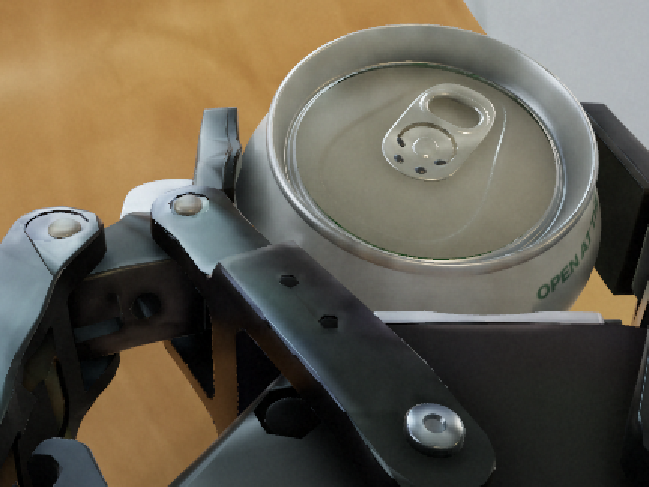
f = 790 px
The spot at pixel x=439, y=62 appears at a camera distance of 15.3 centimeters.
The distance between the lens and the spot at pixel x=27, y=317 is 9.5 centimeters.
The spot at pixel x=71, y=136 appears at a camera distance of 27.1 centimeters.
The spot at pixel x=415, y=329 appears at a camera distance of 10.0 centimeters.
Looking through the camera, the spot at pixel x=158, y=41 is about 28.4 centimeters away.
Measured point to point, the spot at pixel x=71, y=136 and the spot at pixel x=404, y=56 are 15.8 centimeters apart.
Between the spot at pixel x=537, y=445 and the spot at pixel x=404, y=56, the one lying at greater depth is the spot at pixel x=404, y=56.
